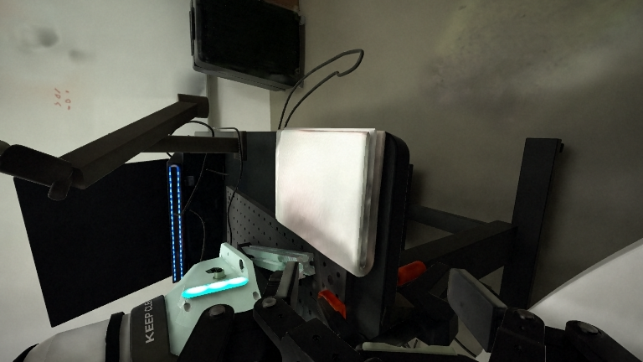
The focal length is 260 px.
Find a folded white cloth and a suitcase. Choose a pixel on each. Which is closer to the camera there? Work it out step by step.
Folded white cloth: at (334, 199), depth ~ 24.6 cm
Suitcase: at (234, 39), depth ~ 149.6 cm
Comparison: 24.6 < 149.6
Closer to the camera: folded white cloth
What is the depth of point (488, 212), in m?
0.854
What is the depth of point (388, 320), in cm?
23.9
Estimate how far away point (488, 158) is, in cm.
84.5
